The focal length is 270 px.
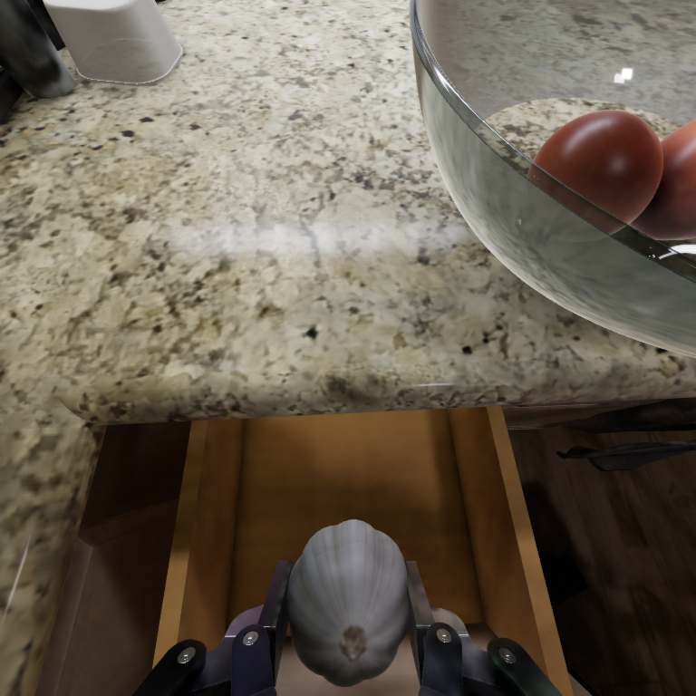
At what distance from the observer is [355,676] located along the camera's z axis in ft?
0.35

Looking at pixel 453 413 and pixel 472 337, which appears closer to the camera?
pixel 472 337

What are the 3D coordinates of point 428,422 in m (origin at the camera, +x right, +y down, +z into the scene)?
(0.092, 0.085, 0.308)

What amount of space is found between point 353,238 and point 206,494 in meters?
0.23

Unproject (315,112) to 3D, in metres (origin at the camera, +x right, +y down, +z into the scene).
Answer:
(-0.029, -0.213, 0.244)

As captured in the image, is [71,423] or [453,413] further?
[453,413]

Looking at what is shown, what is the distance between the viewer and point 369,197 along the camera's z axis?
207 millimetres

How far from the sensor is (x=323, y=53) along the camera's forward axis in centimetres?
28.1

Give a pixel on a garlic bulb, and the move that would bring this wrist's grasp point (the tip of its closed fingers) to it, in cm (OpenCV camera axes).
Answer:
(364, 597), offset (0.7, -1.7, -3.2)

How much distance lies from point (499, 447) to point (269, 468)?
0.733 feet

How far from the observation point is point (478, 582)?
10.01 inches

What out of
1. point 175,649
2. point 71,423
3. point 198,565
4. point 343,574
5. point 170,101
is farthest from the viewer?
point 170,101

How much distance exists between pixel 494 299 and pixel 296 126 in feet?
0.73

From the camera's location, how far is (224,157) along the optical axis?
0.22 metres

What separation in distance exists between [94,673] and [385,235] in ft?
1.17

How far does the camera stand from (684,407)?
0.30m

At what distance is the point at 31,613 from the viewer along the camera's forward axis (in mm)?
122

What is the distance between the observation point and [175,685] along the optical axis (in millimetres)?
81
